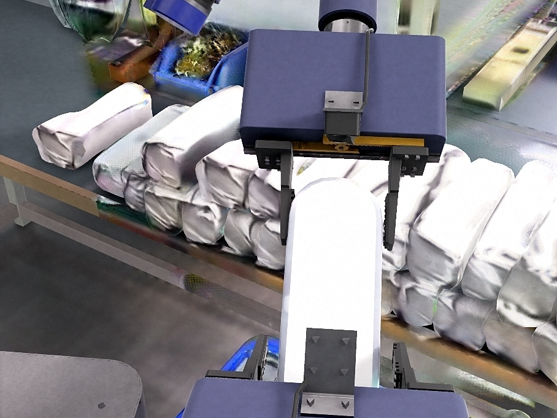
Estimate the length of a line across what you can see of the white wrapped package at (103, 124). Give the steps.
Actual span ~ 20.2 cm
Endpoints: (40, 155), (151, 101)
Span in pixels = sqrt((151 - 40)**2 + (155 - 101)**2) = 123 px
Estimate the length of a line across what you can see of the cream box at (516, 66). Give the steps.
Actual span ~ 7.9 cm
Endpoints: (498, 51), (527, 76)
Span in pixels = sqrt((527 - 498)**2 + (76 - 51)**2) = 38 px
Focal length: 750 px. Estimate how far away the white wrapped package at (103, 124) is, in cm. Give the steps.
Distance from the camera = focal length * actual span / span in pixels = 750 * 20.2 / 123 = 123.2 cm
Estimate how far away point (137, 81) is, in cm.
140.7
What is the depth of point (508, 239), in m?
0.817
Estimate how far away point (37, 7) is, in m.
1.697
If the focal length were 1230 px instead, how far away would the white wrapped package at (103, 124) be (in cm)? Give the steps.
Distance from the camera = focal length * actual span / span in pixels = 1230 * 20.2 / 123 = 202.0 cm
